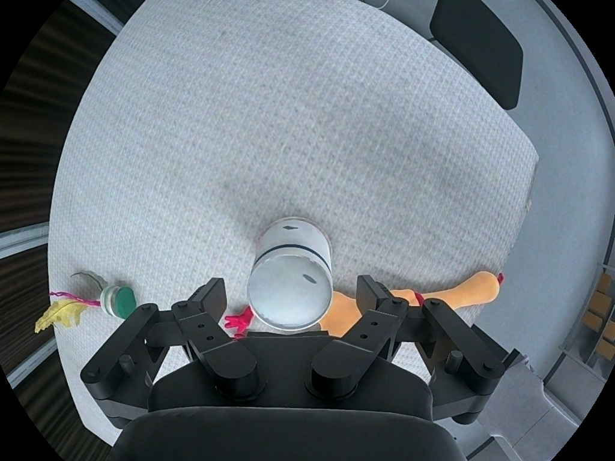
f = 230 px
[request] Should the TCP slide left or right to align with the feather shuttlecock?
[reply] left
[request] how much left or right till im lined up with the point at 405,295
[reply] right: 10.8 cm
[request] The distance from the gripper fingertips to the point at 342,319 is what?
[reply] 7.1 cm
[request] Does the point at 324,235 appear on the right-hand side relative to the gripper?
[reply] yes
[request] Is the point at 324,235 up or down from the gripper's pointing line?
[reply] up
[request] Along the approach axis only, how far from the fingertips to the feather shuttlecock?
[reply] 4.3 cm
